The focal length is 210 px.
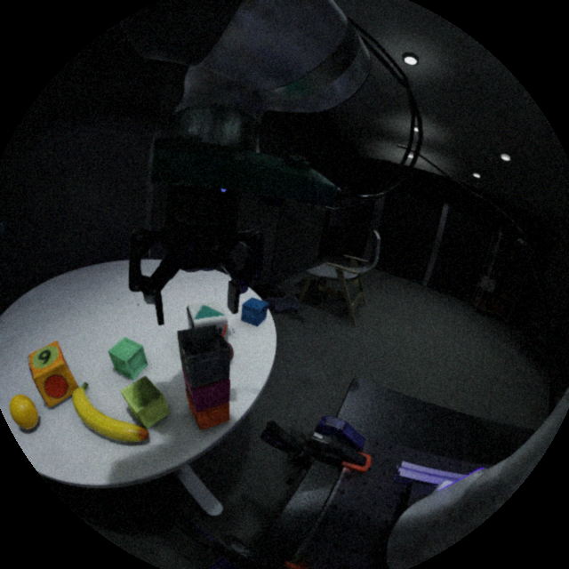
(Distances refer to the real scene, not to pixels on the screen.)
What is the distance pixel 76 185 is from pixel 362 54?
1.21 meters

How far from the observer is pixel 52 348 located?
0.679 feet

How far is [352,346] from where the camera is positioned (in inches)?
71.08

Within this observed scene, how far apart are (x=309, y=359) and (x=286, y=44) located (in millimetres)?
1672

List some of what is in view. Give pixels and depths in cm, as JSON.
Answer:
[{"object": "light green cube", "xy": [149, 412], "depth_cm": 23.6}, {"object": "pink cube", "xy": [213, 394], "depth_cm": 25.2}, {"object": "yellow banana", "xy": [93, 421], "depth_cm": 17.6}, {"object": "grey cube", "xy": [203, 343], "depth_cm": 23.5}, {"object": "armchair", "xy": [337, 269], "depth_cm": 210.1}, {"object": "orange cube", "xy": [205, 418], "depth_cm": 26.3}]

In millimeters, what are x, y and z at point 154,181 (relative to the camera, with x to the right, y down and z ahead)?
(-65, -51, 85)

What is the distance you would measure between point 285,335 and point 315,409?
78.0cm

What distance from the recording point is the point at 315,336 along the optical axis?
6.156ft

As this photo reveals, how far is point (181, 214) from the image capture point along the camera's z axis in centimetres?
16.0

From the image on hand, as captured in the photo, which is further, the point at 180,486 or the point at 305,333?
the point at 305,333

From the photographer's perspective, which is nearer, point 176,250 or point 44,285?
point 176,250

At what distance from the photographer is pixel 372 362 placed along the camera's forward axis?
1.61 meters

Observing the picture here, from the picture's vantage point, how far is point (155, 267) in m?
0.84

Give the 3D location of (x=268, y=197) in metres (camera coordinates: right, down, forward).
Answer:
(-0.012, -0.061, 0.143)

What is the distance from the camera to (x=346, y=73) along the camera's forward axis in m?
0.09

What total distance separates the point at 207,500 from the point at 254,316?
32.80 inches

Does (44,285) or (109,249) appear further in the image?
(109,249)

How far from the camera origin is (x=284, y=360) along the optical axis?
1514 mm
